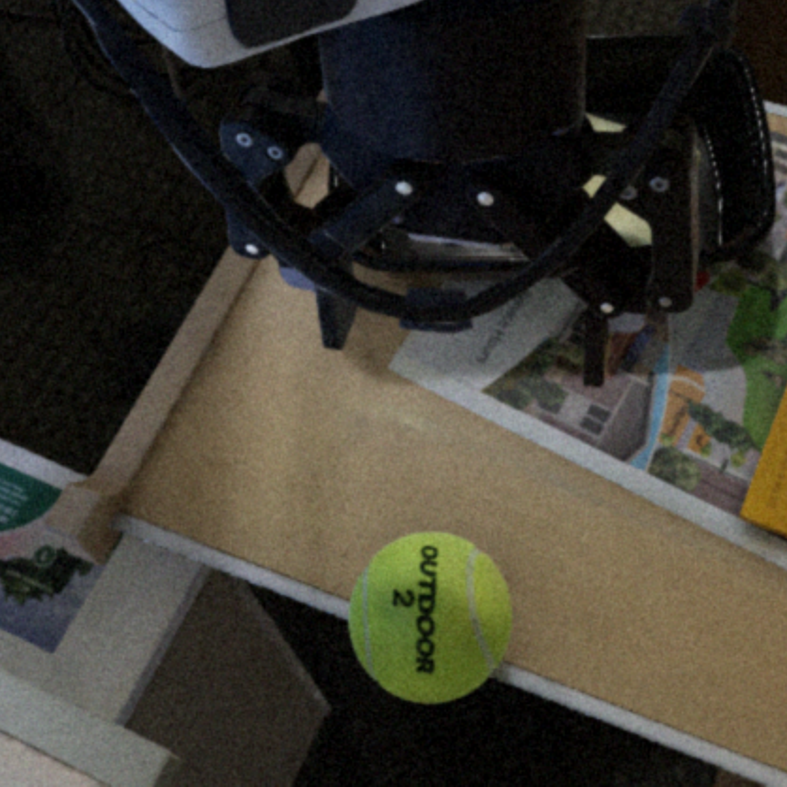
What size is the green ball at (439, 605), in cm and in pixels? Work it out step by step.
Physical span ≈ 6.4 cm
Opposite edges: (376, 680), (485, 553)
Apparent span = √((485 − 376)² + (680 − 553)²) = 167 px
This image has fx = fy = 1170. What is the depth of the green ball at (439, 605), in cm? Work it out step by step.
Depth = focal length × physical span ÷ apparent span = 1170 × 6.4 ÷ 167 = 44.8 cm
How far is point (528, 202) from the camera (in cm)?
35.0
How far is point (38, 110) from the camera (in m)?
1.62
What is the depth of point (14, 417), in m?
1.36
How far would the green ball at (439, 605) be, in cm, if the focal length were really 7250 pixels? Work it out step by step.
Depth = focal length × physical span ÷ apparent span = 7250 × 6.4 ÷ 167 = 277.8 cm
